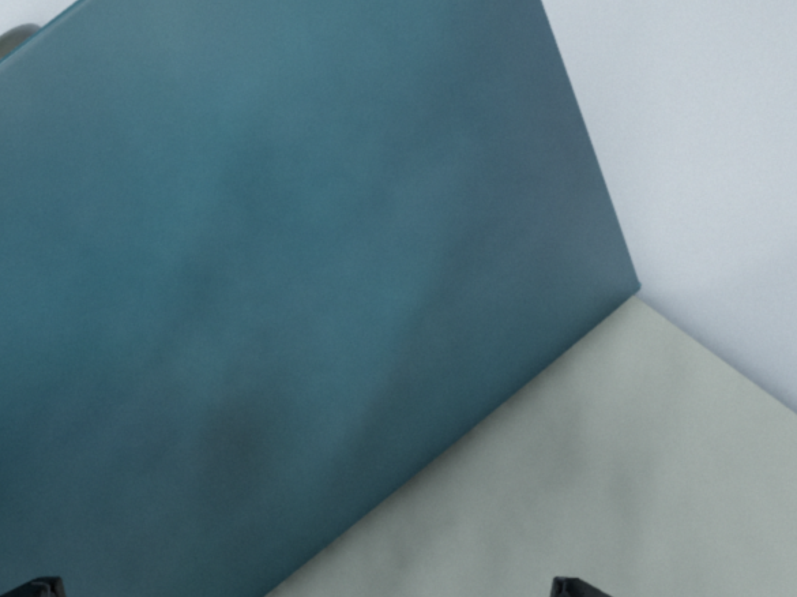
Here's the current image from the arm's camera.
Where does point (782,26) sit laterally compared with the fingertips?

17.0 cm to the right

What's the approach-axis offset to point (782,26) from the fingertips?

20.7 cm

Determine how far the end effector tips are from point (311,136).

9.7 cm

